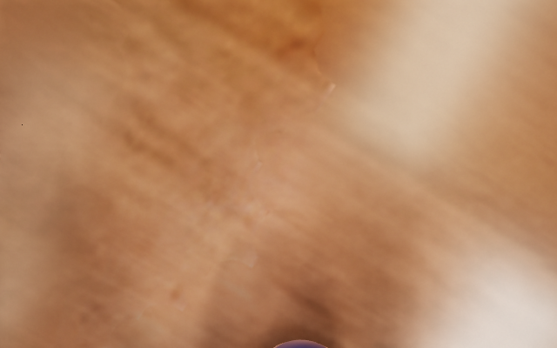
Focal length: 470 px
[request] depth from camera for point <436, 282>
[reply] 13.8 centimetres
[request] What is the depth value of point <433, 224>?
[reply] 13.3 centimetres
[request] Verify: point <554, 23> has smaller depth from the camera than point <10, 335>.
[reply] Yes
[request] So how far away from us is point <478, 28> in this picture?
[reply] 11.8 centimetres
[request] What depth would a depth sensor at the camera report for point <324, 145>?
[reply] 12.8 centimetres
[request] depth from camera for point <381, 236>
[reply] 13.4 centimetres
